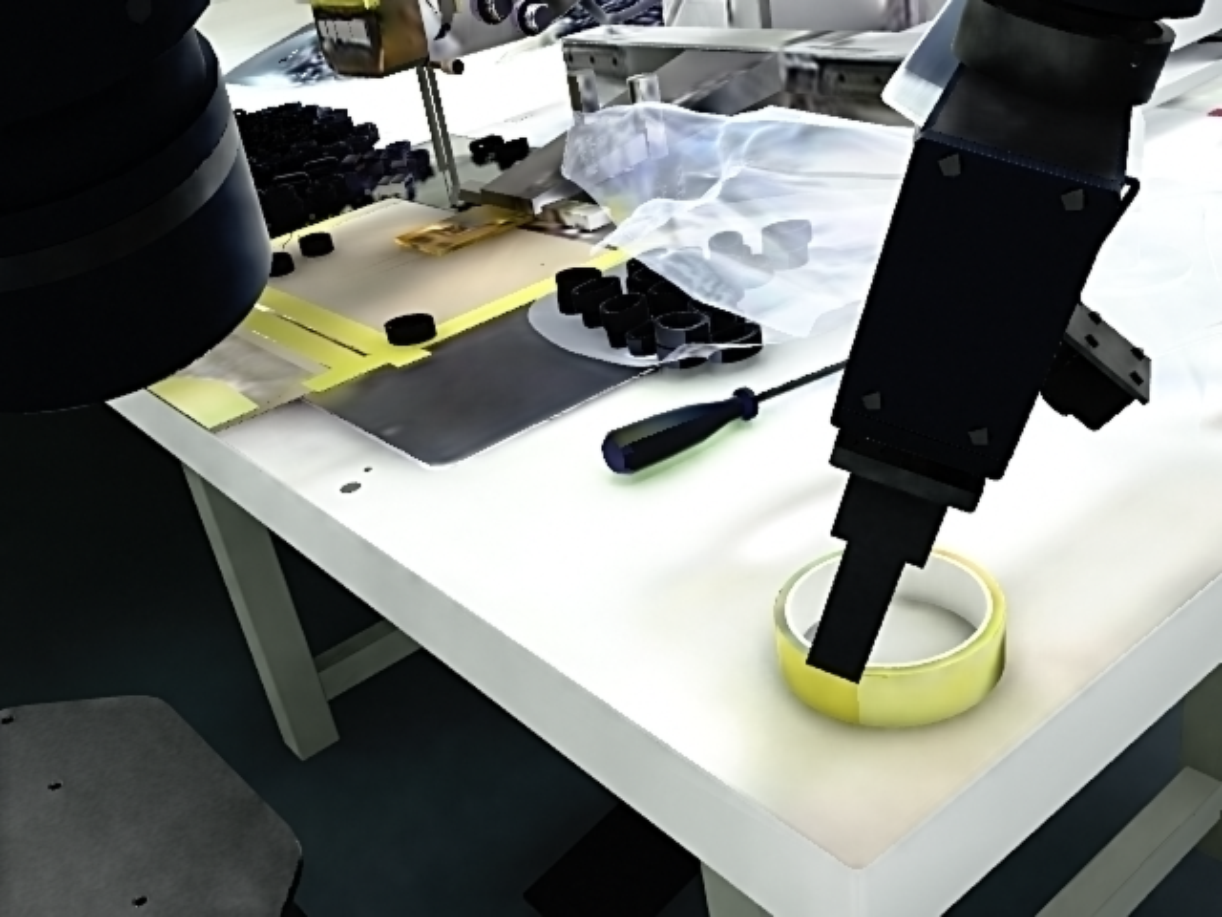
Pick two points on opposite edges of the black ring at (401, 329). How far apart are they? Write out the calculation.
Physical size ~ 3.4 cm
Opposite edges: (387, 334), (435, 324)
Size in the image = sqrt((435 - 387)**2 + (334 - 324)**2) = 49 px
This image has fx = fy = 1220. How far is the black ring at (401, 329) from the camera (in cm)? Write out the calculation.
Distance = focal length * physical size / size in the image = 1220 * 3.4 / 49 = 84.7 cm
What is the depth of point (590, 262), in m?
0.95
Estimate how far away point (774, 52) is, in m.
1.15
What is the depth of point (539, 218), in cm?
107.0
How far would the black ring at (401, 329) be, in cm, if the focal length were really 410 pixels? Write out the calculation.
Distance = focal length * physical size / size in the image = 410 * 3.4 / 49 = 28.4 cm
